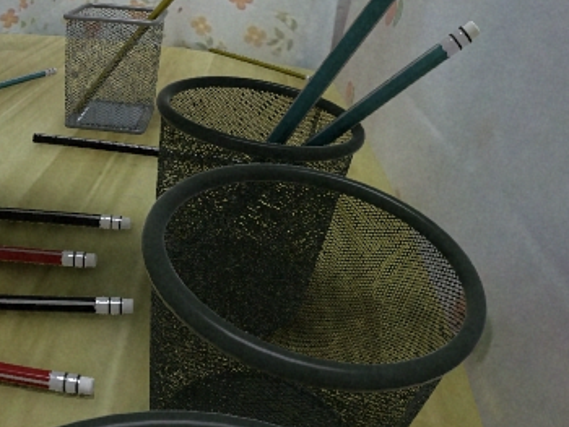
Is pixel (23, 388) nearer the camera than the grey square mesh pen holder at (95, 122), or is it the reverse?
The nearer one is pixel (23, 388).
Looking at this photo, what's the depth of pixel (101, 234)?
Depth: 265 mm.
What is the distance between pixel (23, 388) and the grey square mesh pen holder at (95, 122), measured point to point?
It comes to 262 mm.
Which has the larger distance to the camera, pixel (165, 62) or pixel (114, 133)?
The more distant is pixel (165, 62).
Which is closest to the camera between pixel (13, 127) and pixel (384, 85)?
Pixel (384, 85) is closer to the camera.
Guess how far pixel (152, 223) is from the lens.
The depth is 113 mm.
